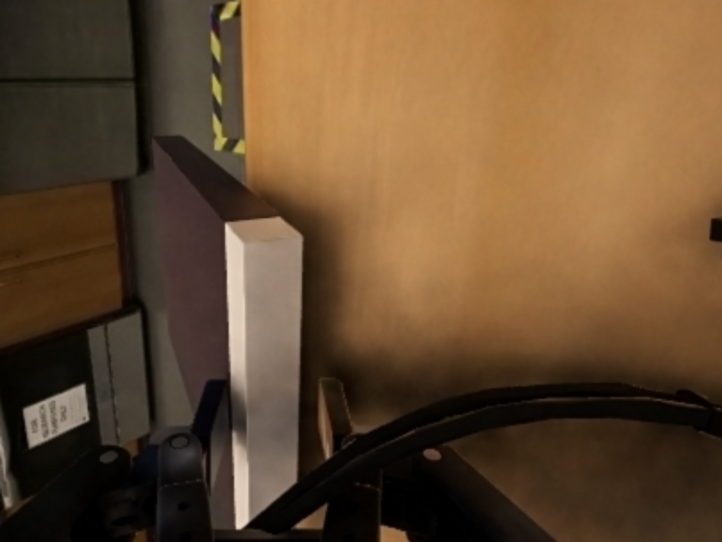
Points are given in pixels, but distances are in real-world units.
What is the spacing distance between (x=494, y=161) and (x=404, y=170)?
27 millimetres

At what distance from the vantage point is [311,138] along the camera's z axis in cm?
16.6

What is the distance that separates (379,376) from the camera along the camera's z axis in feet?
0.581

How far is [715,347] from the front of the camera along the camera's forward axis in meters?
0.117

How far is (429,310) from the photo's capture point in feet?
0.515

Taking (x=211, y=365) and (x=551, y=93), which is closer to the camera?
(x=551, y=93)

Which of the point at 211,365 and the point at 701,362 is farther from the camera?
the point at 211,365

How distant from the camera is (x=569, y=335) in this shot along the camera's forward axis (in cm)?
13.4

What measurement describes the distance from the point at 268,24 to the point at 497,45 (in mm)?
82

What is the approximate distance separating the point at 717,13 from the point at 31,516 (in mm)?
176

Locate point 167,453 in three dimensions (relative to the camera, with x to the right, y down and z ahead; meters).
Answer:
(-0.054, 0.050, 0.131)

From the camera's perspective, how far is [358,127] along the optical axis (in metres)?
0.153

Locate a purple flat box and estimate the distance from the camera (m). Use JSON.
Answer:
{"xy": [256, 296], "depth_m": 0.145}

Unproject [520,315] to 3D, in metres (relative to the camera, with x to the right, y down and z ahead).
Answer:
(0.041, 0.011, 0.140)

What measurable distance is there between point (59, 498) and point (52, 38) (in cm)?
197.9

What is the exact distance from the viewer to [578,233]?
0.126 m

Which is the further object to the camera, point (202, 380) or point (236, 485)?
point (202, 380)

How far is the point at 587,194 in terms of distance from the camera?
0.401ft
